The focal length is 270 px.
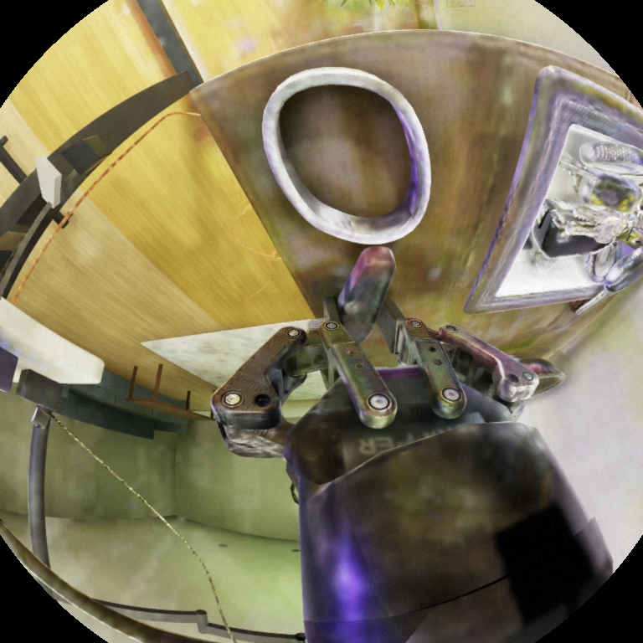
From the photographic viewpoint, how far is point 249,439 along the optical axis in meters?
0.083

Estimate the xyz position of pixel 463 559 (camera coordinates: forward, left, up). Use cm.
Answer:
(2.4, -2.1, -3.5)

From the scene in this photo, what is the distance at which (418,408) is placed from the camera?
8.3 cm

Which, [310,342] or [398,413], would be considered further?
[310,342]

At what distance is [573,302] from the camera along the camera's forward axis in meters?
0.172

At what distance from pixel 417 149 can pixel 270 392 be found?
9.6 cm

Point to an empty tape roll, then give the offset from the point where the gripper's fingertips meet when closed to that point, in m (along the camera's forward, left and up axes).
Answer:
(347, 226), offset (-0.065, 0.013, 0.034)

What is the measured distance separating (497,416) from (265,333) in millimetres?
1858

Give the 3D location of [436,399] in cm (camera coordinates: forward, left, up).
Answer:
(7.8, -3.7, -2.5)

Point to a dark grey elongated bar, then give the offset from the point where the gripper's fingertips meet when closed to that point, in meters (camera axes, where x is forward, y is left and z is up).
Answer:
(364,300), offset (-0.025, -0.001, 0.004)

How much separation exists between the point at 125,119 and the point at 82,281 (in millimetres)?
1530

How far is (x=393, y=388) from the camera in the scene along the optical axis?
92 millimetres

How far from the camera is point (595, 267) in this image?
0.348 feet

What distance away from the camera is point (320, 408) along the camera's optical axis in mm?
84

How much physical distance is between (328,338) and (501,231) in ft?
0.292

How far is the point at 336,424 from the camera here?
78mm

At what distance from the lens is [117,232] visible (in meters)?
0.945

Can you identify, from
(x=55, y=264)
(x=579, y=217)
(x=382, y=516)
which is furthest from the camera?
(x=55, y=264)

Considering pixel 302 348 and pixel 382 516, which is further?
pixel 302 348
